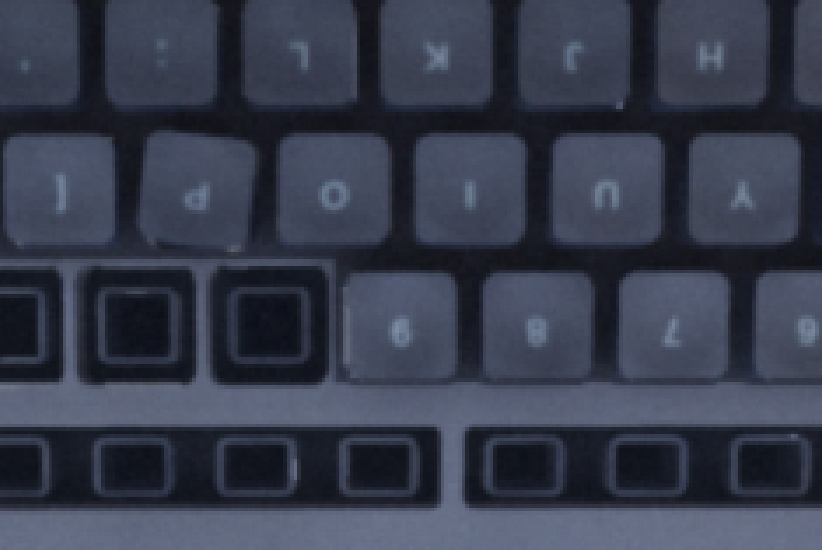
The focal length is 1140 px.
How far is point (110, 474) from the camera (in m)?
0.174
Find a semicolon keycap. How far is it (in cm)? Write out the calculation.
Pixel: (141, 50)
Endpoints: (105, 52), (223, 52)
Apparent span = 223 - 105 = 118 px
Physical span ≈ 1.6 cm
Depth = focal length × physical span / apparent span = 1140 × 1.6 / 118 = 15.5 cm
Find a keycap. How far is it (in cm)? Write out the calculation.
Pixel: (785, 338)
Endpoints: (802, 270), (802, 377)
Apparent span = 377 - 270 = 107 px
Physical span ≈ 1.5 cm
Depth = focal length × physical span / apparent span = 1140 × 1.5 / 107 = 16.0 cm
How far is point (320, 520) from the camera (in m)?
0.167
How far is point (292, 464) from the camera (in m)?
0.168
